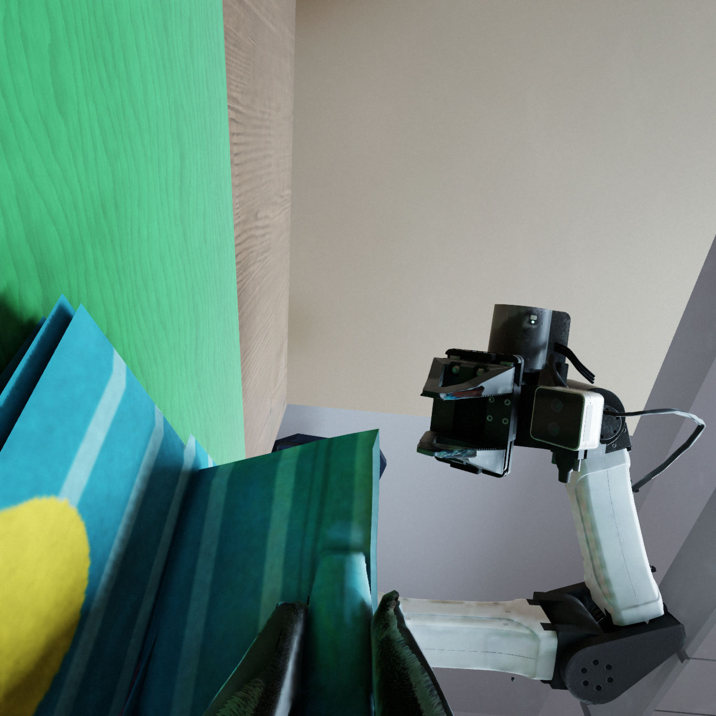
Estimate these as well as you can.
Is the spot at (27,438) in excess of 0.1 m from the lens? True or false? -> false
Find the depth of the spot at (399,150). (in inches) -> roughly 30.1 in
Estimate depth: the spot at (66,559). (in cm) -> roughly 8.3 cm
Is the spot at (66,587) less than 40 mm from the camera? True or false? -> false
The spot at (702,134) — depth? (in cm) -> roughly 74.1 cm
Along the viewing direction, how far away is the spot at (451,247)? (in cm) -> roughly 83.1 cm
